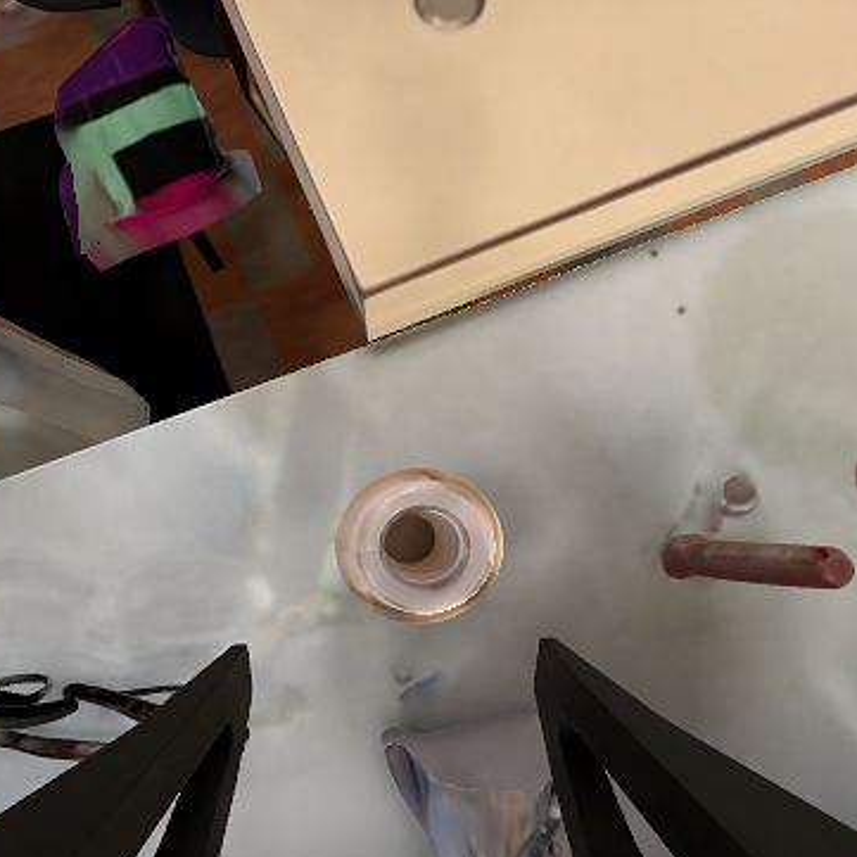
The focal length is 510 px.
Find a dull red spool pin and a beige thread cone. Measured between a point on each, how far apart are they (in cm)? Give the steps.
Dull red spool pin: pixel (801, 568), depth ≈ 15.0 cm
Beige thread cone: pixel (414, 547), depth ≈ 15.7 cm
Offset across the image ≈ 11.3 cm
Depth offset = 15.7 − 15.0 = 0.7 cm
Straight-line distance = √(offset across the image² + depth offset²) = √(11.3² + 0.7²) = 11.3 cm
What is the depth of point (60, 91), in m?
0.551
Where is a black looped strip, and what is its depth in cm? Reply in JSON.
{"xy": [3, 706], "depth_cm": 16.8}
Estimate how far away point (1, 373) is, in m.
0.320
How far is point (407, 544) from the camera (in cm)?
15.7
